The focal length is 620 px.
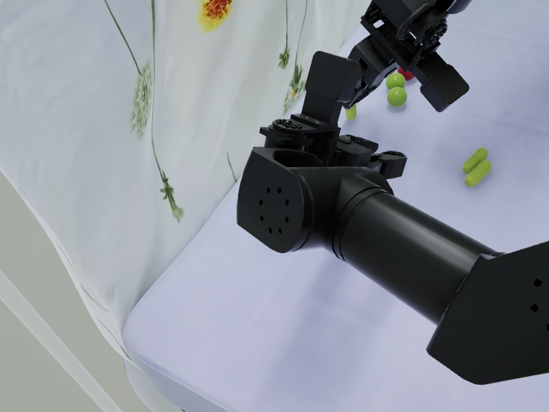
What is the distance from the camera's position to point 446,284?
1.508ft

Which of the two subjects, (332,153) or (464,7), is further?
(464,7)

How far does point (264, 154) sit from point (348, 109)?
499mm

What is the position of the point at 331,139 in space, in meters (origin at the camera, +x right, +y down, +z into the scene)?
(0.063, -0.074, 0.683)

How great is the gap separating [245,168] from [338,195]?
9.4 cm

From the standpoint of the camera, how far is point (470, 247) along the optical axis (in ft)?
1.552

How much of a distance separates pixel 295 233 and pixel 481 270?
0.562ft

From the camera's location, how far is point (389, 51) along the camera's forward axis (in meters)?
0.848

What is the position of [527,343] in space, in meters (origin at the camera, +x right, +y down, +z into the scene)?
(0.154, 0.084, 0.376)

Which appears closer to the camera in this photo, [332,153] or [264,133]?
[264,133]

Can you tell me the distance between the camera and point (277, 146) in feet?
2.065

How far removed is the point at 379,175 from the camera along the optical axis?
1.981 feet

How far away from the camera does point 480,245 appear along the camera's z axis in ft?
1.569

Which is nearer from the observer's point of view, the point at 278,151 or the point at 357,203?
the point at 357,203

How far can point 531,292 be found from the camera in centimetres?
37.9

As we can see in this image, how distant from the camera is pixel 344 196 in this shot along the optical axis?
21.57 inches

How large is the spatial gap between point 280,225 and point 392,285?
0.363 feet
